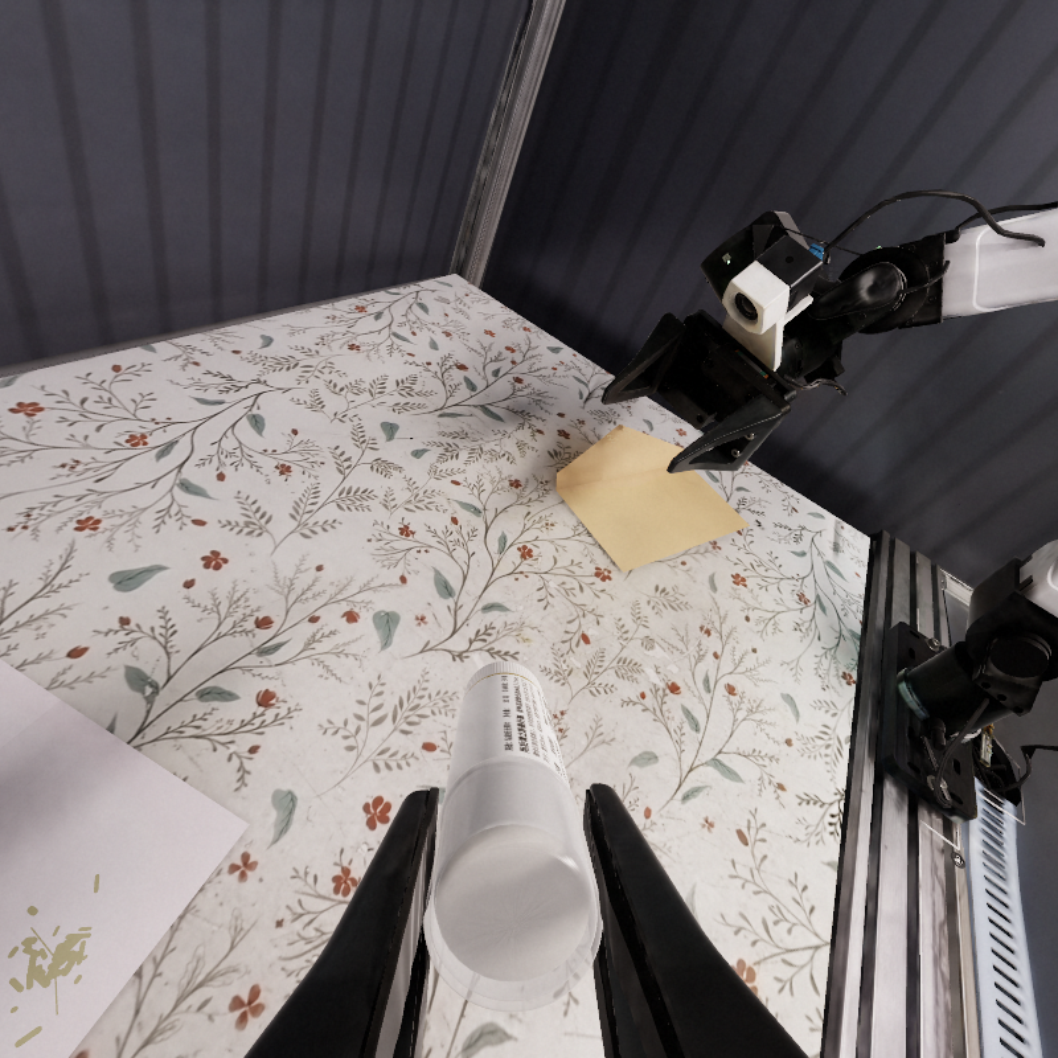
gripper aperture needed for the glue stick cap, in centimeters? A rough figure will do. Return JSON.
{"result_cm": 2}
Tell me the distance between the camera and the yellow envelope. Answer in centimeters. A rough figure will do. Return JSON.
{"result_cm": 59}
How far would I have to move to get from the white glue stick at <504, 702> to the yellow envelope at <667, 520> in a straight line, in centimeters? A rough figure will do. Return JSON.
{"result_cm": 49}
